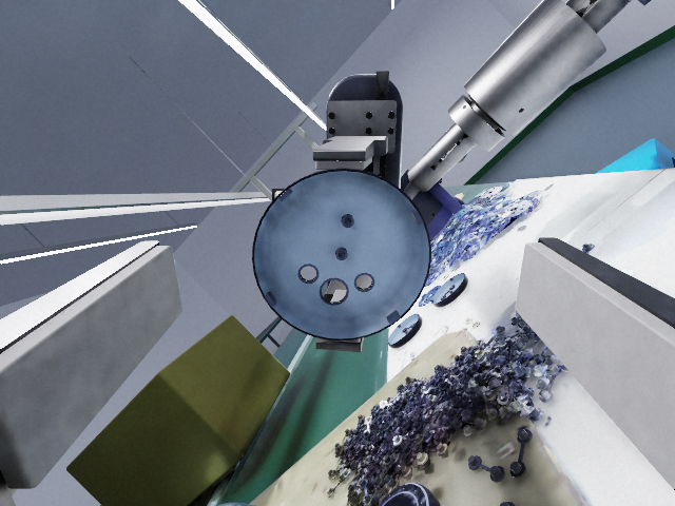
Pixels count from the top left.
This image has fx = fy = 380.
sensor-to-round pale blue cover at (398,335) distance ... 599 millimetres
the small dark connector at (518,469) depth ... 214 millimetres
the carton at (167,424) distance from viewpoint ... 641 millimetres
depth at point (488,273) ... 518 millimetres
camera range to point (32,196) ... 1086 millimetres
